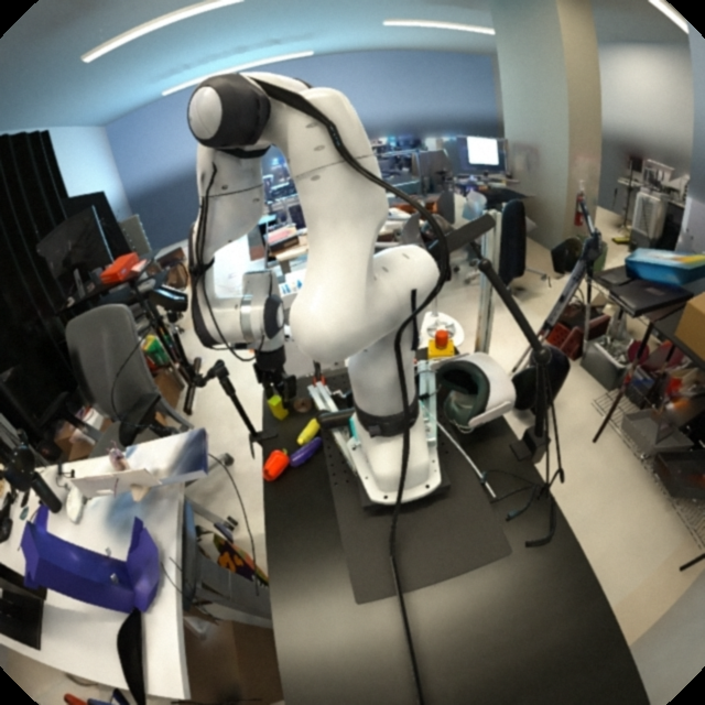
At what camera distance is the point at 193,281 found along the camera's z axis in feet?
1.754

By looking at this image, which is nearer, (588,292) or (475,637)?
(475,637)

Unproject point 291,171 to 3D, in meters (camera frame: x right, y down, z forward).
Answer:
(-0.074, -0.219, 0.347)

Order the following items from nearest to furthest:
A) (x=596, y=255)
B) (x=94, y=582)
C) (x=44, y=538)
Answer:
(x=44, y=538), (x=94, y=582), (x=596, y=255)

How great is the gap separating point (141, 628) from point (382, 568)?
0.463 m

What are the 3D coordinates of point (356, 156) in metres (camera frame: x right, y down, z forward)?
(0.004, -0.223, 0.325)

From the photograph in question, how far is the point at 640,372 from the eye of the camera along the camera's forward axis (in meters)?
1.354

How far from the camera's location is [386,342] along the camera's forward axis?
503 mm

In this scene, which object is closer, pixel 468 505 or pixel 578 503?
pixel 468 505

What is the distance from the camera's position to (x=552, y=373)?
1278mm

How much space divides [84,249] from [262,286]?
1.753m

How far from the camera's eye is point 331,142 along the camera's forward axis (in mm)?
309

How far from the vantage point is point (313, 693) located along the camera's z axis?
13.04 inches

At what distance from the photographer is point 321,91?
28.9 cm

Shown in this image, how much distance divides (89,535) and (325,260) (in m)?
0.779

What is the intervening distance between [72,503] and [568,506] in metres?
1.750

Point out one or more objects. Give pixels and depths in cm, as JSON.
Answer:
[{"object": "purple folded stand", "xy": [132, 578], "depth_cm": 39.3}, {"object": "black tapering slab", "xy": [131, 639], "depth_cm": 30.8}]

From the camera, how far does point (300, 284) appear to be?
1.141 meters
